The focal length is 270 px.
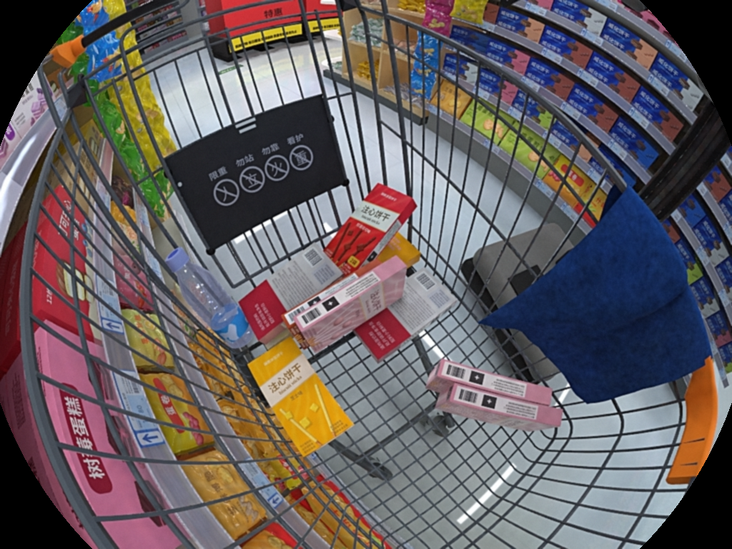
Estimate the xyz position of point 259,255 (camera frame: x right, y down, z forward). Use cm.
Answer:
(-40.1, -7.1, 94.7)

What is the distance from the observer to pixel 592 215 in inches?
6.34

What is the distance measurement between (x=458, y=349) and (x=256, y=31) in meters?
0.937

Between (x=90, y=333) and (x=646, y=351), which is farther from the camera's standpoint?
(x=90, y=333)

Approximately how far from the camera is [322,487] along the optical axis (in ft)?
0.829

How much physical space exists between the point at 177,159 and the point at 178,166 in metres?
0.010

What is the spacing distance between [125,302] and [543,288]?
63.9cm

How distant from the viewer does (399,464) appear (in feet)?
2.120

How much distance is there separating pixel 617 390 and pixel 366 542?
55.6 cm

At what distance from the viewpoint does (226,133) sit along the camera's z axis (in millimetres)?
272

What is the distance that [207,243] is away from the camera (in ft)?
1.057

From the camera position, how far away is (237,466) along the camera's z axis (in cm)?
15.2

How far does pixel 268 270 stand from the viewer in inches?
36.24

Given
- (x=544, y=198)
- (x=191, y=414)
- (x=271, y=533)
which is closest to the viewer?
(x=271, y=533)

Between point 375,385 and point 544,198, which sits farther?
point 544,198

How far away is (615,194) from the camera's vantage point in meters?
0.144

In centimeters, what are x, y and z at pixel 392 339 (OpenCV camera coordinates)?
(3.7, 9.2, 36.8)
